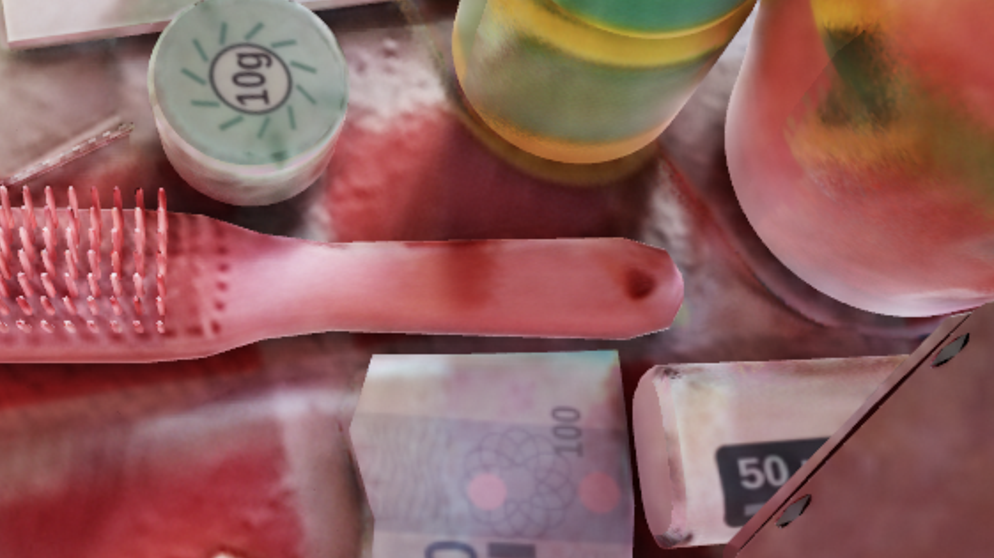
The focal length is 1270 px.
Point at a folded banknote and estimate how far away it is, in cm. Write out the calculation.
Position in the image: (505, 521)
Edge pixels: (370, 509), (634, 504)
Size in the image = sqrt((634 - 370)**2 + (509 - 504)**2) = 264 px
Physical size ~ 6.5 cm
Distance from the camera = focal length * physical size / size in the image = 1270 * 6.5 / 264 = 31.3 cm
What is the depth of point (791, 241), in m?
0.315
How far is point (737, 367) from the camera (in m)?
0.294
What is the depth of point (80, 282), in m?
0.303
